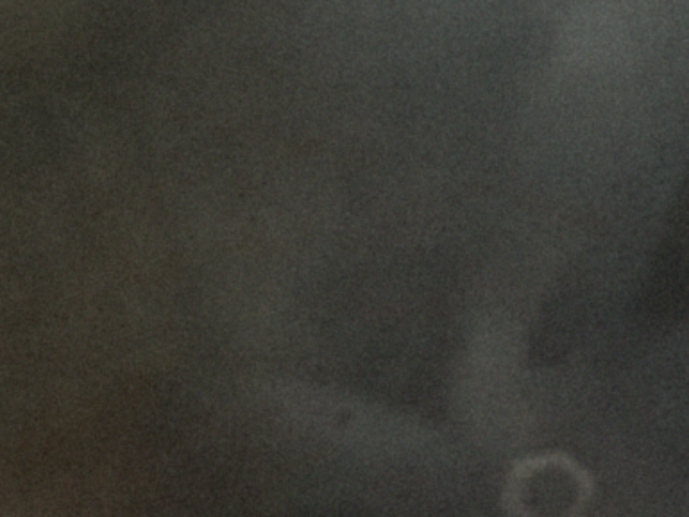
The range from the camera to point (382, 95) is 100 mm.
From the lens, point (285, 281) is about 107 mm away.
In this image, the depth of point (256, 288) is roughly 107 mm.
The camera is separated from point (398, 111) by 101 mm.
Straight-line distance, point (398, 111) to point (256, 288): 33 mm.
